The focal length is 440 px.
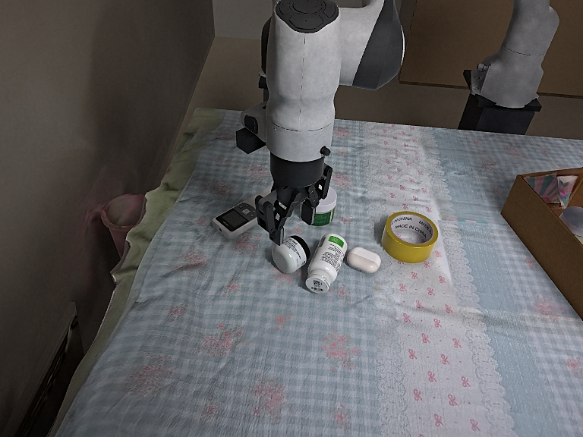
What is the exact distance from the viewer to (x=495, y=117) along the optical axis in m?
1.223

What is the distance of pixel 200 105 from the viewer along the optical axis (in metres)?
2.175

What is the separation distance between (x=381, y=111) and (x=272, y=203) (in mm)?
1740

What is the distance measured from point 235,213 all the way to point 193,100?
60.96 inches

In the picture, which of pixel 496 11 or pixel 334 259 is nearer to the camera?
pixel 334 259

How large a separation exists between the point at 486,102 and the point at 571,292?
0.659m

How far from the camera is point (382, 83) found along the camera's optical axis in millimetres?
576

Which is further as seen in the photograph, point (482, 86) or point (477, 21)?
point (477, 21)

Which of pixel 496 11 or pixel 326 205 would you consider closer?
pixel 326 205

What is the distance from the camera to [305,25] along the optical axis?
456mm

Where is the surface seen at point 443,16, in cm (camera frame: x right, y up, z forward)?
(73.8, 98.1, 212.7)

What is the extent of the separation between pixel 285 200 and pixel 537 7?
0.861m

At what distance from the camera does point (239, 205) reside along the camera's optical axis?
2.759 ft

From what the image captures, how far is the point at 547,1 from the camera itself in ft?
3.366

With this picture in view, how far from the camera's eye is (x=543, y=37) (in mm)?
1082

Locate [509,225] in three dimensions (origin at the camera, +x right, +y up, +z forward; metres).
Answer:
(0.428, -0.014, 0.861)

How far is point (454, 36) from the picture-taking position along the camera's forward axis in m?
2.188

